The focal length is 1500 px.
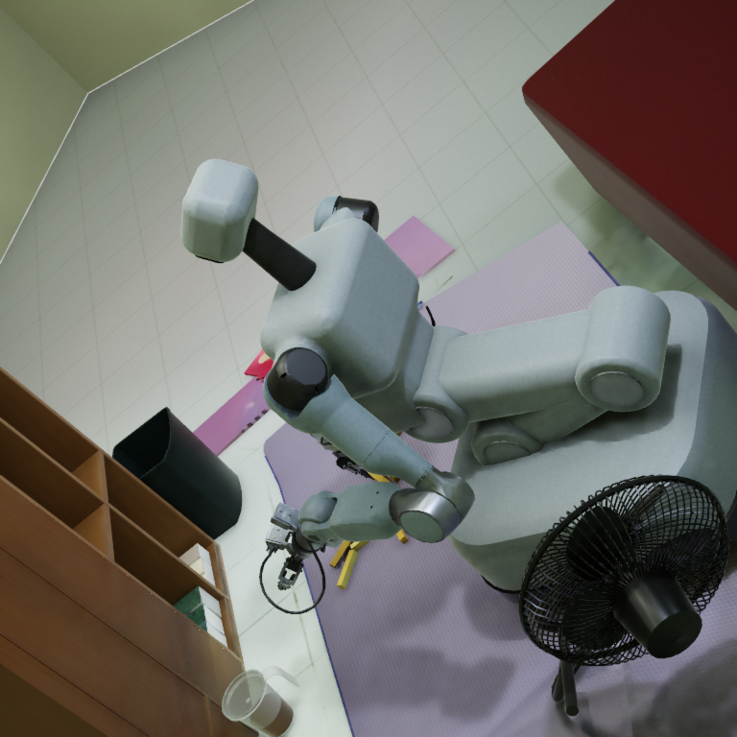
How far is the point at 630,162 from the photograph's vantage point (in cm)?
314.0

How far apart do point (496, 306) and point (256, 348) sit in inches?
37.32

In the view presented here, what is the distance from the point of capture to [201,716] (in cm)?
322.3

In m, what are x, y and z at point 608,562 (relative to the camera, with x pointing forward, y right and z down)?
(2.374, 0.379, 0.307)

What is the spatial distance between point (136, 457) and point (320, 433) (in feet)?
4.676

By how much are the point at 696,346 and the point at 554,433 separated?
316 millimetres

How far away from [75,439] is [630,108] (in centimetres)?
154.6

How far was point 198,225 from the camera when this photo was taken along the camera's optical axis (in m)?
2.702

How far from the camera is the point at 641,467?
2.742m

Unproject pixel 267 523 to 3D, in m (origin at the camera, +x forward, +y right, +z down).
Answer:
(3.901, -0.263, 0.402)

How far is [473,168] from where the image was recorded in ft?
14.327

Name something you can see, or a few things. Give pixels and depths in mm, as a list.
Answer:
- clear plastic jug (273,724): 3313 mm
- green white box (183,606): 3710 mm
- clear plastic container (231,707): 3313 mm
- black fan (637,580): 2414 mm

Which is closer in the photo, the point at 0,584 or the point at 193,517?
the point at 0,584

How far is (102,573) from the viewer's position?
129.32 inches

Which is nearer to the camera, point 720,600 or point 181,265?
point 720,600

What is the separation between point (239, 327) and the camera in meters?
4.669

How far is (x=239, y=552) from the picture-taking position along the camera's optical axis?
12.795 feet

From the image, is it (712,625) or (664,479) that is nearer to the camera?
(664,479)
